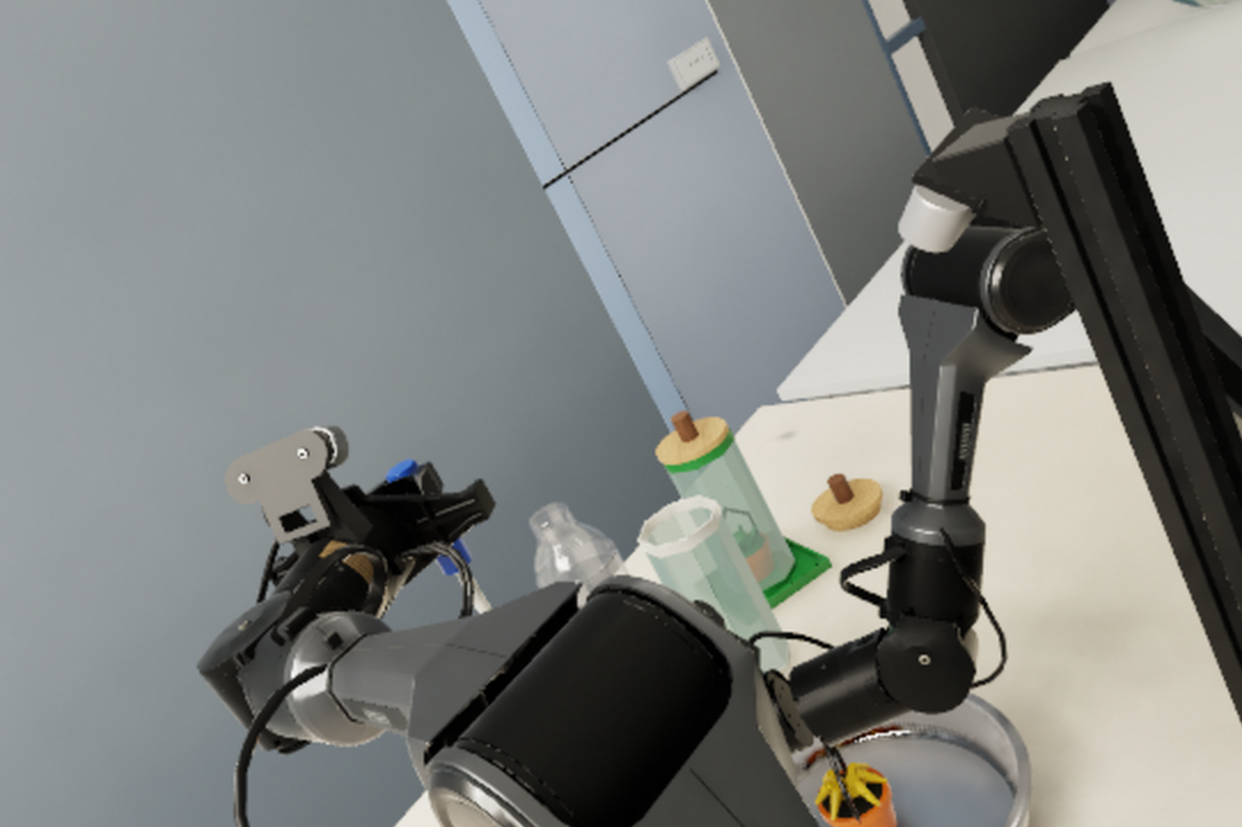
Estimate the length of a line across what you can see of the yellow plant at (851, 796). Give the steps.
Real size ≈ 5.5 cm
Endpoints: (826, 822), (877, 771)
Apparent size = √((877 - 826)² + (822 - 771)²) = 72 px
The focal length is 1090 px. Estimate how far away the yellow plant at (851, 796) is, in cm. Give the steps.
Depth = focal length × real size / apparent size = 1090 × 5.5 / 72 = 83.3 cm
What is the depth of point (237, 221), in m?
1.542
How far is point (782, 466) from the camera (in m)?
1.447
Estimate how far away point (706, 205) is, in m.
2.060
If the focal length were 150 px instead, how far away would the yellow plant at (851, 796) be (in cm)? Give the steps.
Depth = focal length × real size / apparent size = 150 × 5.5 / 72 = 11.5 cm
